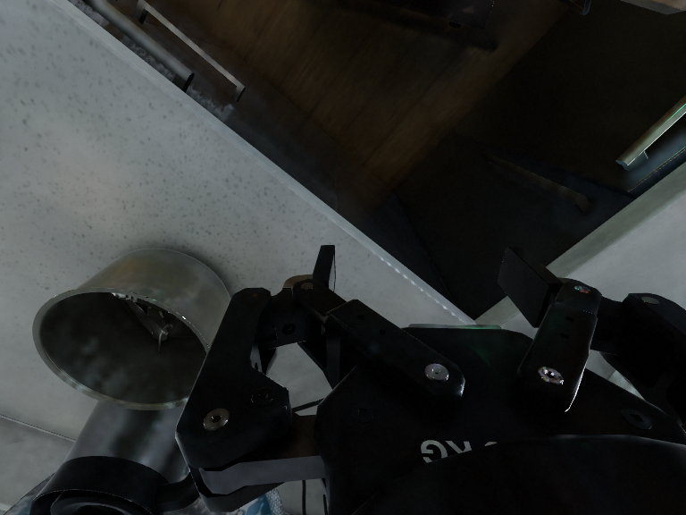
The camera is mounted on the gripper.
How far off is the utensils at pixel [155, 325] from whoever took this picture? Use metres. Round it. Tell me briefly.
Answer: Relative to the camera, the utensils at pixel [155, 325] sits at a depth of 0.40 metres.
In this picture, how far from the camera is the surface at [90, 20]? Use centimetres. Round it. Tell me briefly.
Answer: The surface at [90, 20] appears at a camera distance of 29 centimetres.
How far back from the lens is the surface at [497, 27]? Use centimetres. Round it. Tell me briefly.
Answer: The surface at [497, 27] lies at roughly 101 centimetres from the camera.
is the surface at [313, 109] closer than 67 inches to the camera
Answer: Yes
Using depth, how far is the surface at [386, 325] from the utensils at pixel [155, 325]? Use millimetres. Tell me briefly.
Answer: distance from the surface at [386, 325] to the utensils at pixel [155, 325] is roughly 416 millimetres
